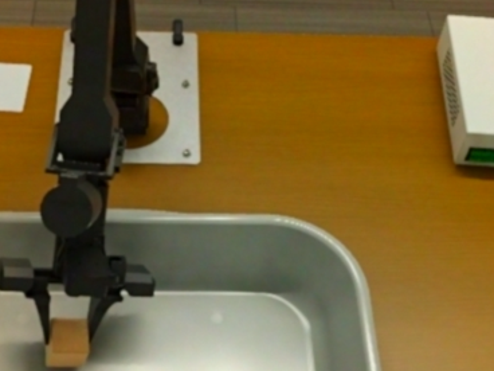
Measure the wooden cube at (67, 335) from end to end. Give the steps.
True span ≈ 6.1 cm
Opposite edges: (67, 318), (67, 366)
Span in the image = 366 - 318 = 48 px
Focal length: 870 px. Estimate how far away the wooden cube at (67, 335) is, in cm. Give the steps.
Distance from the camera = focal length * true span / span in the image = 870 * 6.1 / 48 = 110.6 cm
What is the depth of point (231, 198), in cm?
127.1
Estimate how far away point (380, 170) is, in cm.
132.3
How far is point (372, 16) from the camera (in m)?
2.671
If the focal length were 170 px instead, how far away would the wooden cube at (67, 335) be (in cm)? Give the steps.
Distance from the camera = focal length * true span / span in the image = 170 * 6.1 / 48 = 21.6 cm
